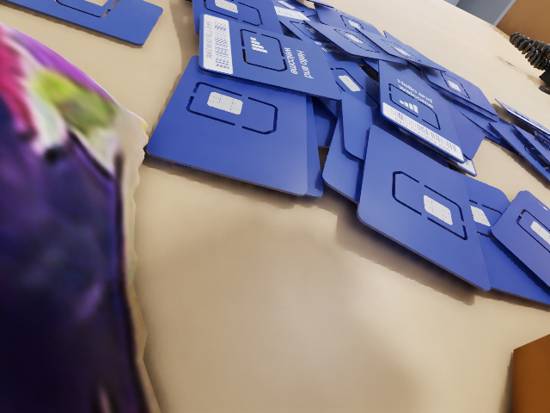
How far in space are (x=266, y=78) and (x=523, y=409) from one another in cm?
11.7

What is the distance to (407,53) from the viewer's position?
216 millimetres

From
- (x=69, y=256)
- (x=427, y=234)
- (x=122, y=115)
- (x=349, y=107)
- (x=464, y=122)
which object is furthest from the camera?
(x=464, y=122)

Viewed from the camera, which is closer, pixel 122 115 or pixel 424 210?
pixel 122 115

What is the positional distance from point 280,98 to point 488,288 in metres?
0.088

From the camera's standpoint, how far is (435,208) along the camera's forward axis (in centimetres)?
10.5

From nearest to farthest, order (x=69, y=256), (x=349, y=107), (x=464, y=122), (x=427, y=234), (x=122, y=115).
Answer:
(x=69, y=256), (x=122, y=115), (x=427, y=234), (x=349, y=107), (x=464, y=122)

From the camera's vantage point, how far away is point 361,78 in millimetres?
163

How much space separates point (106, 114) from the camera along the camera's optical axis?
0.064 meters

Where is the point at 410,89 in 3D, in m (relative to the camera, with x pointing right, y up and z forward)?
(0.066, 0.057, 0.160)

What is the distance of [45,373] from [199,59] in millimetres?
106

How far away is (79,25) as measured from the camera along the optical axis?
0.368 ft

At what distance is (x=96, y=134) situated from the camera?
0.059 m

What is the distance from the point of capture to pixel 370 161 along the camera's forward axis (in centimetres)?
10.7

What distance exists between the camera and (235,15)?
14.9 cm

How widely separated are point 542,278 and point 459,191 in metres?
0.037

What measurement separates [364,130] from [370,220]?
0.050m

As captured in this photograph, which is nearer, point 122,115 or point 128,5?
point 122,115

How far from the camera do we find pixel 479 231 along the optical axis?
0.363 feet

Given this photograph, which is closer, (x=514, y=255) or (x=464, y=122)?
(x=514, y=255)

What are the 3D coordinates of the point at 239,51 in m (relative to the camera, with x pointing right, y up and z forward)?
(-0.014, 0.060, 0.125)

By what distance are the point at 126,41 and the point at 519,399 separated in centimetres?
15.4

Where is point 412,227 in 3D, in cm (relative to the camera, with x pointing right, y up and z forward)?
(3.9, -0.6, 9.3)
